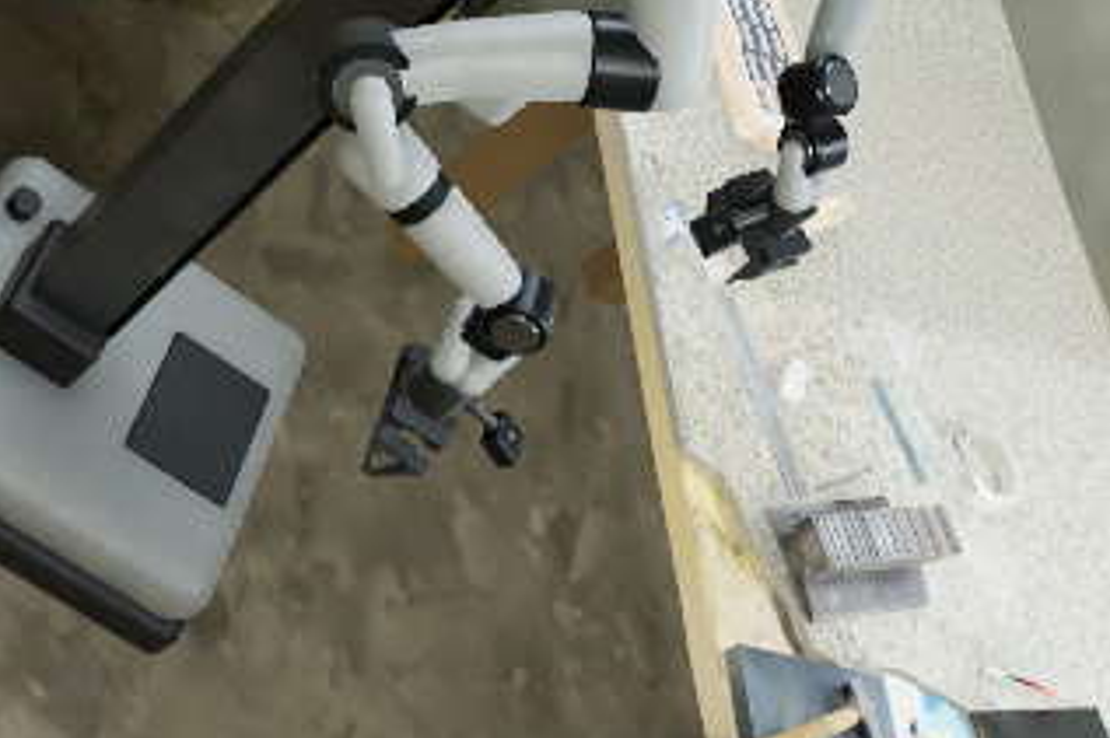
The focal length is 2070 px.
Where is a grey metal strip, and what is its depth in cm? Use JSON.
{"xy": [737, 327], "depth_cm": 222.0}
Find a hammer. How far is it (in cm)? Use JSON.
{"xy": [856, 697], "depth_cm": 198.8}
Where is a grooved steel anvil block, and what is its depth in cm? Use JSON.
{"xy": [845, 540], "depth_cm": 204.2}
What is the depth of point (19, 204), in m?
2.561
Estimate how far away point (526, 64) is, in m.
1.784
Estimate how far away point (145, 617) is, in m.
2.513
